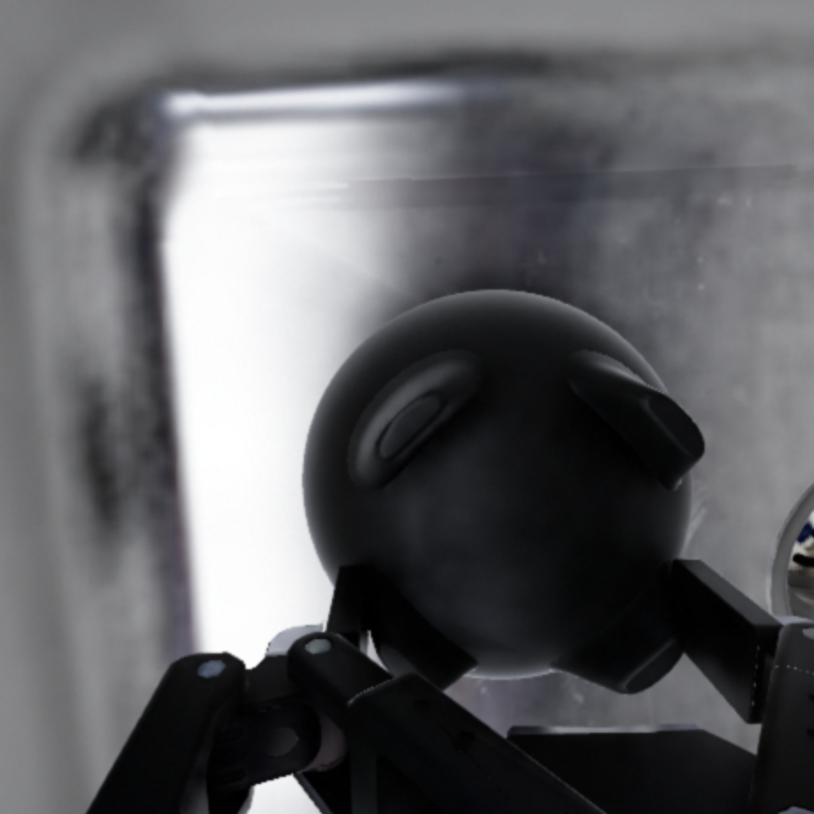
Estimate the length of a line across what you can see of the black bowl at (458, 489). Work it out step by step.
Actual size ≈ 10.5 cm
Edges: (302, 487), (693, 495)
Apparent size = √((693 - 302)² + (495 - 487)²) = 391 px
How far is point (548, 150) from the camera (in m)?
0.184
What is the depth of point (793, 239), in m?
0.190
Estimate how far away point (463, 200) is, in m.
0.187
